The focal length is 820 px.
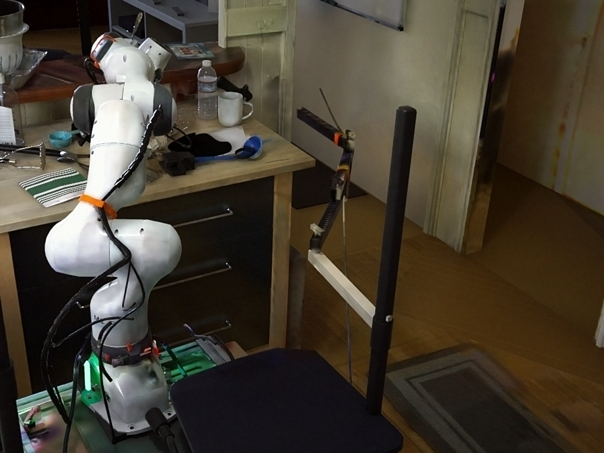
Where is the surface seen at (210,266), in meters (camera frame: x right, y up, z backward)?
(-0.282, -0.123, -2.520)

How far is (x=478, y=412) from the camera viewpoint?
286.8 cm

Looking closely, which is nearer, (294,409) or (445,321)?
(294,409)

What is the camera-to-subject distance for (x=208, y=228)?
245.5 cm

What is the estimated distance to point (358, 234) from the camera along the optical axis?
13.180 ft

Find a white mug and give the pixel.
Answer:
(234, 103)

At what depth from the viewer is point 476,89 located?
3.59 metres

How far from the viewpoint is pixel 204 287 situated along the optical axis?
2.54 m

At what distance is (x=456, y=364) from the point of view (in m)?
3.11

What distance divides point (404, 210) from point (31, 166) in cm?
143.1

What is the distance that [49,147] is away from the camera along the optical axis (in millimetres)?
2507

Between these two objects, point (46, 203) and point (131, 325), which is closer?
point (131, 325)

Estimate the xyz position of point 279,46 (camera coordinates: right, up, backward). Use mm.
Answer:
(-87, 687, -3117)

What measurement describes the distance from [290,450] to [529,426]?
1.64 m

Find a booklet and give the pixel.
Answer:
(193, 49)

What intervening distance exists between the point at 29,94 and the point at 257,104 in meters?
0.95

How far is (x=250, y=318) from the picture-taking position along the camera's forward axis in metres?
2.71

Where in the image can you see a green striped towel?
(56,189)

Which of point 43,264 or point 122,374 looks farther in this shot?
point 43,264

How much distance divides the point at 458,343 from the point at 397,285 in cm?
46.6
